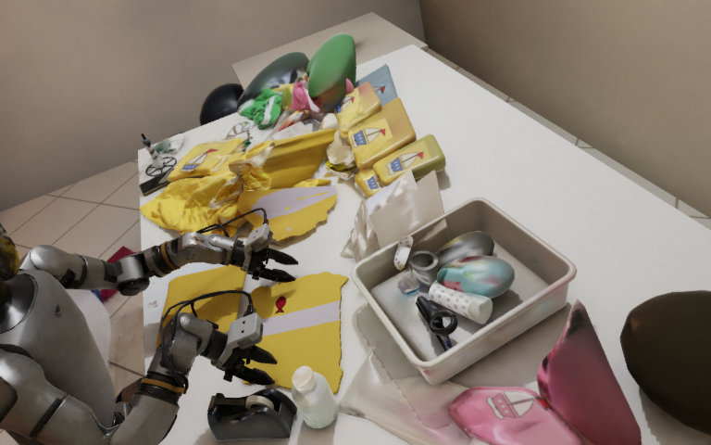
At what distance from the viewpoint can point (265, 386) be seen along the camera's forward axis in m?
0.96

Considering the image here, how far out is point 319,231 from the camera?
127.4 centimetres

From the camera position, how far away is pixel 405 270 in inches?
41.71

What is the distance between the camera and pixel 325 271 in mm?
1160

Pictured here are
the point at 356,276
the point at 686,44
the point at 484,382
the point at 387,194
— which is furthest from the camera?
the point at 686,44

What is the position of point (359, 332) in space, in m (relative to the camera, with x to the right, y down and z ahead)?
(0.008, 0.213, 1.005)

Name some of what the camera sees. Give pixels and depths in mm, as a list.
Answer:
- dark pink wedge (565,368): 733 mm
- yellow cloth (304,205): 1323 mm
- black tape dispenser (259,421): 847 mm

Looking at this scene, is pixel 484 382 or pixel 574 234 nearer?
pixel 484 382

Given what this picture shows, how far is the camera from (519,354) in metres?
0.89

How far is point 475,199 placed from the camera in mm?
1086

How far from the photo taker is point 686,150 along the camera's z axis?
1.99 m

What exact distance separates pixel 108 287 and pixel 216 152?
65.4cm

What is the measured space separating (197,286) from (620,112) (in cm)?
194.1

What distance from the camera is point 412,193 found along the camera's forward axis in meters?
1.20

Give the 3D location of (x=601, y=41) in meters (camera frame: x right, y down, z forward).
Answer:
(1.034, -0.762, 2.180)

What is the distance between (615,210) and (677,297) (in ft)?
1.20

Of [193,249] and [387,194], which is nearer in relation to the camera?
[193,249]

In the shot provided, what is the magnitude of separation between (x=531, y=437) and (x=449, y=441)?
0.405 ft
